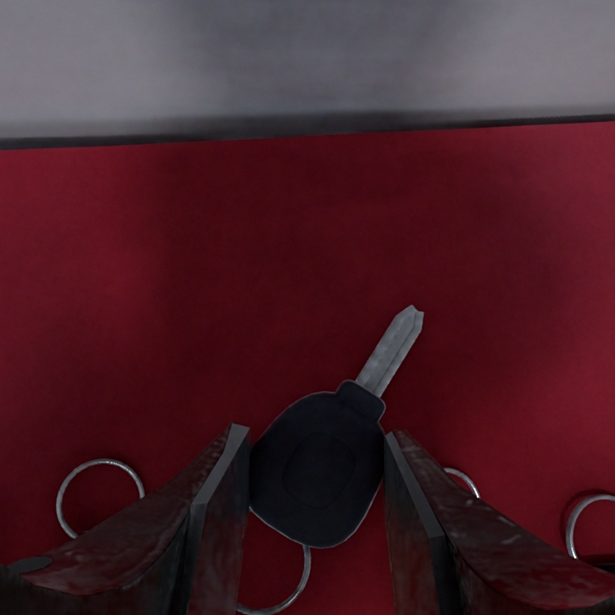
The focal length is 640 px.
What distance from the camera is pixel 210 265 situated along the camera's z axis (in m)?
0.190

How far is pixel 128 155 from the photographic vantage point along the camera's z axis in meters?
0.187

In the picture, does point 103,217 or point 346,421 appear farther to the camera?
point 103,217

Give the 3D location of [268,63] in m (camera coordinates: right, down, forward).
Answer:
(-0.009, -0.058, 0.153)

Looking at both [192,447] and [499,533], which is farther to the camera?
[192,447]

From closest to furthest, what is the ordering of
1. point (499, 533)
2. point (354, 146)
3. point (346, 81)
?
point (499, 533)
point (346, 81)
point (354, 146)

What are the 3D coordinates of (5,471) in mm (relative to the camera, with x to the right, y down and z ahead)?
(-89, 48, 187)

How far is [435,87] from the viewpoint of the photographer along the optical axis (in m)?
0.172

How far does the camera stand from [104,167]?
0.187 m

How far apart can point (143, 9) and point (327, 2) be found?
0.118 feet

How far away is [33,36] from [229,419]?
0.111 meters

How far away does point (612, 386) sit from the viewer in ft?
0.629

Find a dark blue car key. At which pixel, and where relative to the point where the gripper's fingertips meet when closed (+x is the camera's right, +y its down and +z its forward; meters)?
[319,436], offset (0.001, 0.003, 0.002)

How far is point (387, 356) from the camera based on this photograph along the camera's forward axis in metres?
0.150

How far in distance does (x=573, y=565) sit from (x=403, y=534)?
0.137ft

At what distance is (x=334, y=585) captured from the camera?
0.617ft

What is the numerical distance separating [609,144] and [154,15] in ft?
0.450

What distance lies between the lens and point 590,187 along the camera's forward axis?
0.629ft
